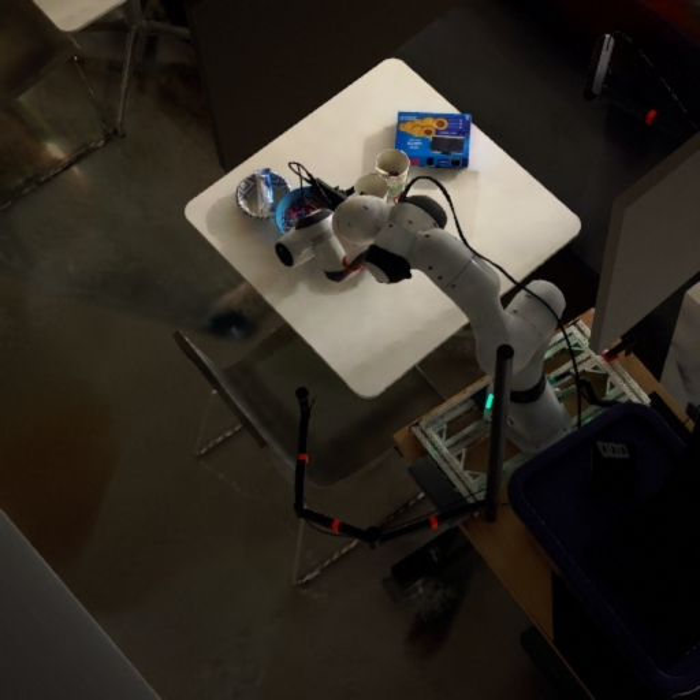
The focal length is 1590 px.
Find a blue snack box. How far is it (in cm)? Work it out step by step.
Position in the image: (427, 129)
Opposite edges: (396, 138), (469, 141)
Size in pixels = √((469 - 396)² + (141 - 138)²) = 73 px
Physical size ≈ 19.6 cm
Depth = focal length × physical size / size in pixels = 1590 × 19.6 / 73 = 426.9 cm
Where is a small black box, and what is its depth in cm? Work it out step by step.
Position in the image: (609, 460)
Opposite edges: (612, 494), (615, 443)
Size in pixels = √((615 - 612)² + (494 - 443)²) = 51 px
Physical size ≈ 11.5 cm
Depth = focal length × physical size / size in pixels = 1590 × 11.5 / 51 = 358.5 cm
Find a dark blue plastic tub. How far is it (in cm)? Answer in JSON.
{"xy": [547, 505], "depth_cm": 348.0}
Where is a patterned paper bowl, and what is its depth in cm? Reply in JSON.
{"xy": [245, 186], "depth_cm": 420.9}
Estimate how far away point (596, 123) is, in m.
4.582
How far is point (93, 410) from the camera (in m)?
4.794
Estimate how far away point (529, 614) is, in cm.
358.8
